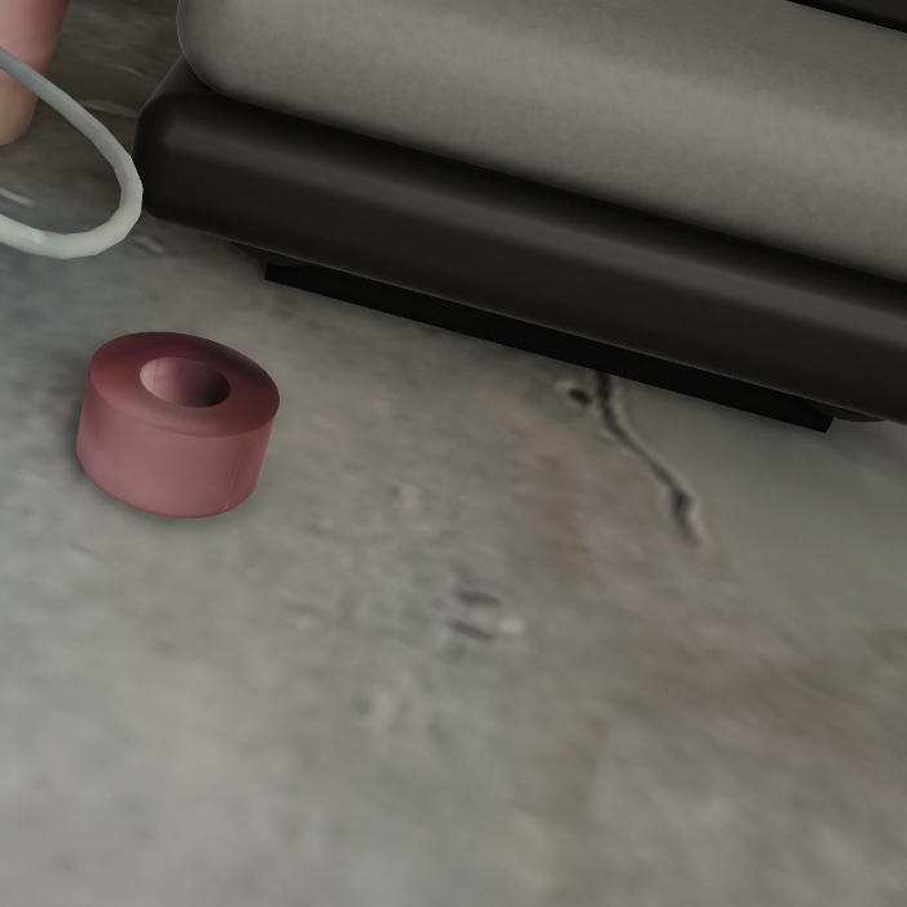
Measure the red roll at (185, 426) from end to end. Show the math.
Real size ≈ 8.1 cm
Opposite edges: (82, 406), (267, 443)
Size in pixels = sqrt((267 - 82)^2 + (443 - 406)^2) = 189 px
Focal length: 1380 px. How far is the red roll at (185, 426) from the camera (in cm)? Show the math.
Distance from the camera = focal length * real size / size in pixels = 1380 * 8.1 / 189 = 59.1 cm
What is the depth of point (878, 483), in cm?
76.3
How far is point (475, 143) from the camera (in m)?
0.658
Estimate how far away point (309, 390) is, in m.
0.708
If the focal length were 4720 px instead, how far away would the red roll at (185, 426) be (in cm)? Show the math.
Distance from the camera = focal length * real size / size in pixels = 4720 * 8.1 / 189 = 202.3 cm
